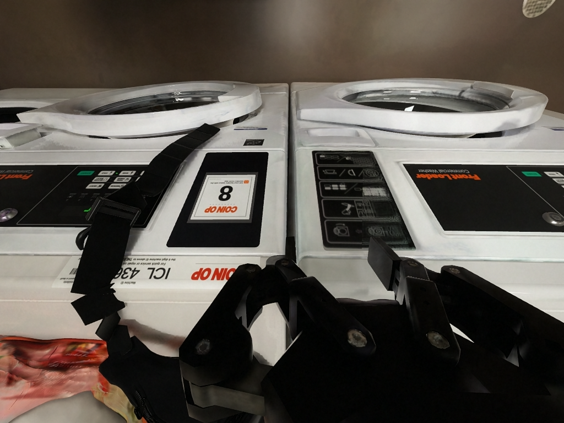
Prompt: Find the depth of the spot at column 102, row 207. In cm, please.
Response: ~22.2 centimeters

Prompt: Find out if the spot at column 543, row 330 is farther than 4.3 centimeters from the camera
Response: Yes

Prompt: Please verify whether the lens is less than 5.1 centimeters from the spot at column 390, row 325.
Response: No

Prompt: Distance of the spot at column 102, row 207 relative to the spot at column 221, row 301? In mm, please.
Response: ~210 millimeters

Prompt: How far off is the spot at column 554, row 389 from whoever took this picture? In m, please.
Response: ~0.066 meters

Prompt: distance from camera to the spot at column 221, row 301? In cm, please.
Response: ~9.1 centimeters

